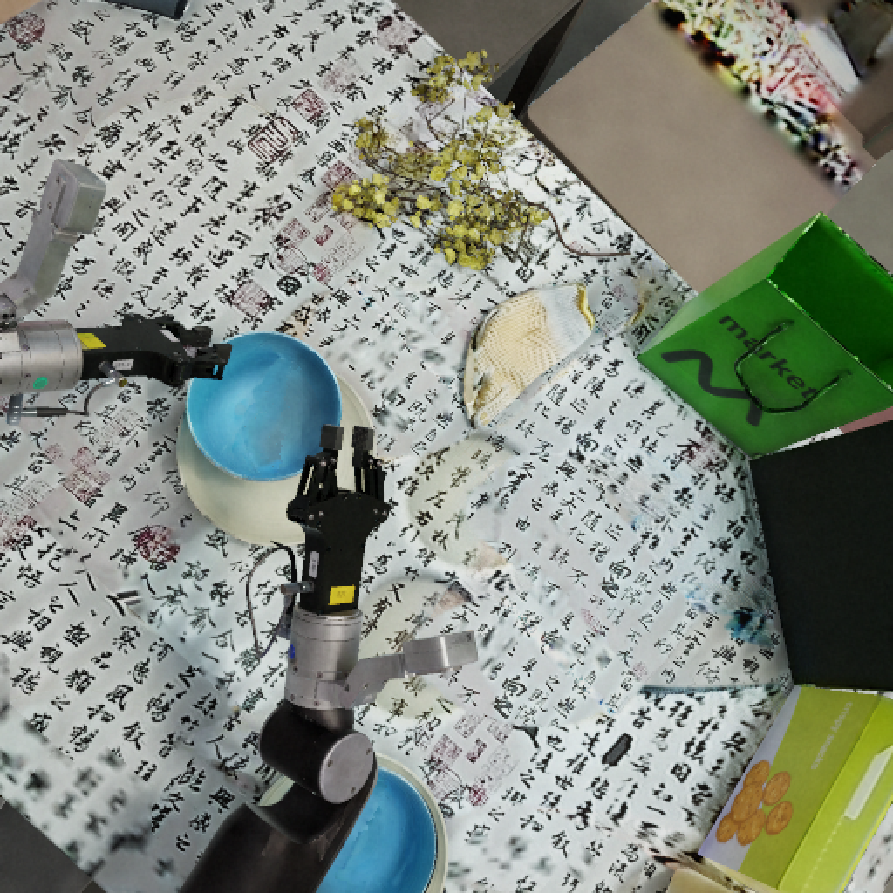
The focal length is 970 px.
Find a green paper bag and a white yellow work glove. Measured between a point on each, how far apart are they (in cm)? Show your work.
Green paper bag: pixel (796, 335), depth ≈ 89.7 cm
White yellow work glove: pixel (520, 327), depth ≈ 107.9 cm
Difference in the image plane ≈ 24.3 cm
Depth difference = 107.9 − 89.7 = 18.2 cm
Total distance = √(difference in the image plane² + depth difference²) = √(24.3² + 18.2²) = 30.4 cm
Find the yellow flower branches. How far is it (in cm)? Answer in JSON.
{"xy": [363, 140], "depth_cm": 108.6}
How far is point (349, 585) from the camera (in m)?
0.787
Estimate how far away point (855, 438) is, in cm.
94.8
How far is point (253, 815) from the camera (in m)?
0.765
